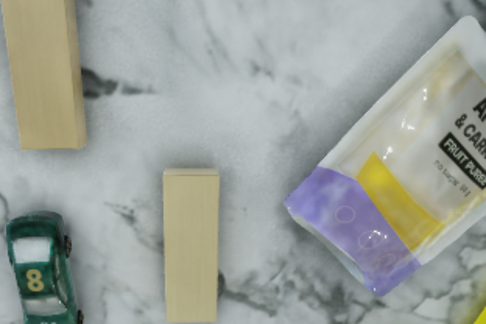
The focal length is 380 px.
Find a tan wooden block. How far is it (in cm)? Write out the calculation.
Location: (49, 42)
Edge pixels: (7, 56), (79, 47)
Size in the image = sqrt((79 - 7)^2 + (56 - 47)^2) = 73 px
Real size ≈ 2.8 cm
Distance from the camera = focal length * real size / size in the image = 380 * 2.8 / 73 = 14.6 cm
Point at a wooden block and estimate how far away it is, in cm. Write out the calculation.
Location: (181, 259)
Edge pixels: (191, 168), (191, 322)
Size in the image = 322 - 168 = 154 px
Real size ≈ 7.6 cm
Distance from the camera = focal length * real size / size in the image = 380 * 7.6 / 154 = 18.8 cm
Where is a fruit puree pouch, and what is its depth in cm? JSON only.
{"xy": [446, 105], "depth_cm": 15.8}
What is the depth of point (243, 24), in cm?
16.9
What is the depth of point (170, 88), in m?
0.18
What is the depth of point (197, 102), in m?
0.18
